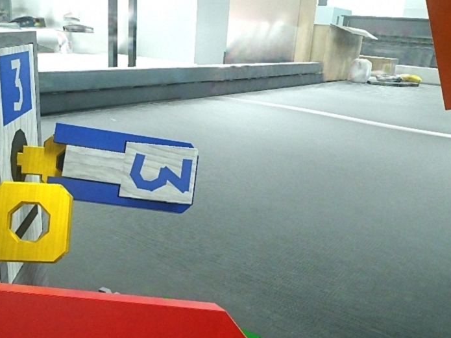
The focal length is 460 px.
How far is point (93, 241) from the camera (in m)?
0.411
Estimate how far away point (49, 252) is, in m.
0.149
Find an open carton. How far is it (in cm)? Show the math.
Pixel: (328, 52)
Opposite edges: (339, 80), (346, 26)
Size in pixels = sqrt((346 - 339)^2 + (80 - 26)^2) = 54 px
True size: about 24.6 cm
Depth = focal length * true size / size in pixels = 460 * 24.6 / 54 = 209.6 cm
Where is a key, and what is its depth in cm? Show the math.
Pixel: (0, 209)
Opposite edges: (8, 261), (13, 181)
Size in pixels = sqrt((13 - 8)^2 + (261 - 181)^2) = 80 px
True size: about 2.6 cm
Depth = focal length * true size / size in pixels = 460 * 2.6 / 80 = 14.9 cm
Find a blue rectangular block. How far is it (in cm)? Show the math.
Pixel: (118, 172)
Opposite edges: (59, 160), (195, 181)
Size in pixels = sqrt((195 - 59)^2 + (181 - 160)^2) = 138 px
True size: about 6.6 cm
Depth = focal length * true size / size in pixels = 460 * 6.6 / 138 = 22.0 cm
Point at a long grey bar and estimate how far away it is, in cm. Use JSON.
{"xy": [72, 106], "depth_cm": 95.8}
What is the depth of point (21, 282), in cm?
22.4
